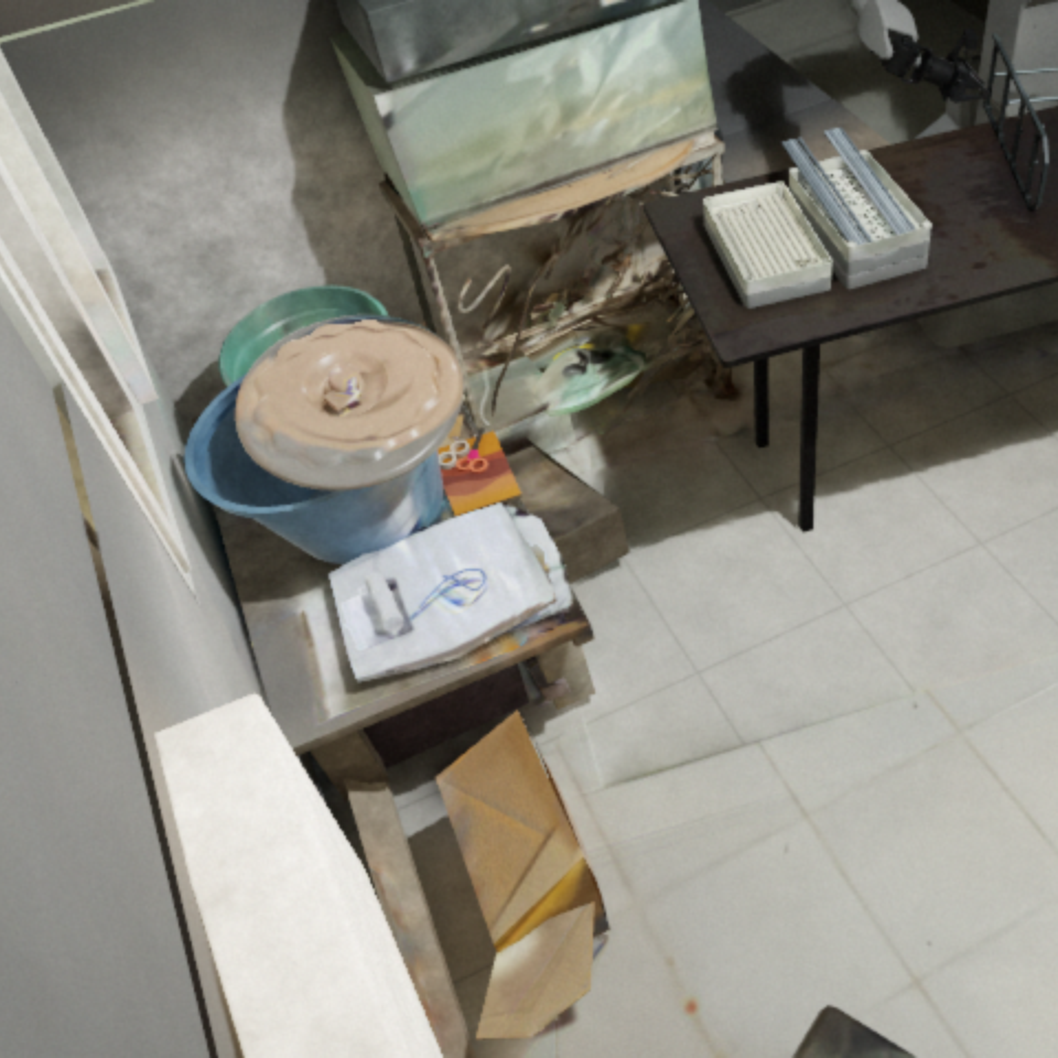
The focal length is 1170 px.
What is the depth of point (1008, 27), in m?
2.760
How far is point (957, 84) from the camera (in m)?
2.585
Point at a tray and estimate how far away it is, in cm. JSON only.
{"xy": [902, 254], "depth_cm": 236.2}
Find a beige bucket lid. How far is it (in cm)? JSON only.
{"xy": [316, 448], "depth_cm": 208.3}
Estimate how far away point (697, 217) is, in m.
2.583
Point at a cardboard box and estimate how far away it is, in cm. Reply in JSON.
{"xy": [499, 816], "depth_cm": 213.5}
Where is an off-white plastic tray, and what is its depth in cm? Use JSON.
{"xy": [889, 243], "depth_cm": 232.9}
